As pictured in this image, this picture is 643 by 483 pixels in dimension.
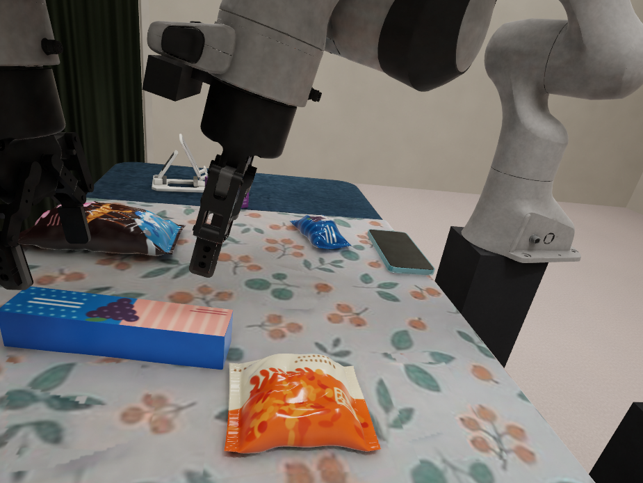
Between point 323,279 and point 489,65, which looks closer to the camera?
point 323,279

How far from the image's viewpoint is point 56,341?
0.39 meters

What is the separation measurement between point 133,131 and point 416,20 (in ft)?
3.50

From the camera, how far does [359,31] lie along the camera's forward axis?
361 millimetres

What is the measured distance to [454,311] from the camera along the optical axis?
0.58m

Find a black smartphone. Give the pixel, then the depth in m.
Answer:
(395, 250), 0.713 m

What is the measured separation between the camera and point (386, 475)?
326 millimetres

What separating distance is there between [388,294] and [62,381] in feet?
1.30

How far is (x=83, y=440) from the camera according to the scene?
0.32 metres

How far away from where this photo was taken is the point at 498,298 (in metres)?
0.83

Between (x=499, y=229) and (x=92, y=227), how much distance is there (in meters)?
0.67

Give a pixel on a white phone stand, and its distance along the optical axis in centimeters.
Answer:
(160, 179), 86.5 centimeters

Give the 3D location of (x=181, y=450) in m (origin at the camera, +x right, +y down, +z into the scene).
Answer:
(-0.108, 0.162, 0.320)

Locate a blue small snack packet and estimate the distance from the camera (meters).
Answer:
(321, 239), 0.698 meters

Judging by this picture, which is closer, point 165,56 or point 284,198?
point 165,56

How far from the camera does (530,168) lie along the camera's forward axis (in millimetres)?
742

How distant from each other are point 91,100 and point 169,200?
0.49 meters

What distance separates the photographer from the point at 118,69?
1.11 m

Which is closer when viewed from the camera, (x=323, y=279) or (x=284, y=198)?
(x=323, y=279)

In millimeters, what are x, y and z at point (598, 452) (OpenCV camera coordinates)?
(905, 689, 1370)
